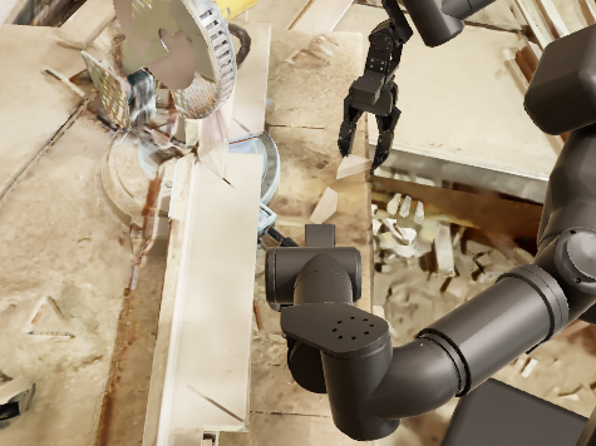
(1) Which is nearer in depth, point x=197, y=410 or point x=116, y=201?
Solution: point x=197, y=410
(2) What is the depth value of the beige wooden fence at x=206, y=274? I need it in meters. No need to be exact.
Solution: 1.6
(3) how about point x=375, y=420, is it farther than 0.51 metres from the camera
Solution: Yep.
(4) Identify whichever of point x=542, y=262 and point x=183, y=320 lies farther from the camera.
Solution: point x=183, y=320
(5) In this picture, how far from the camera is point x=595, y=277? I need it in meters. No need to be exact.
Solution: 1.1
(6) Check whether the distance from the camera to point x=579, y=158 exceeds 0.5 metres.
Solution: Yep.
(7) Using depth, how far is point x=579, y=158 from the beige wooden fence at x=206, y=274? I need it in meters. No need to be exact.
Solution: 0.7
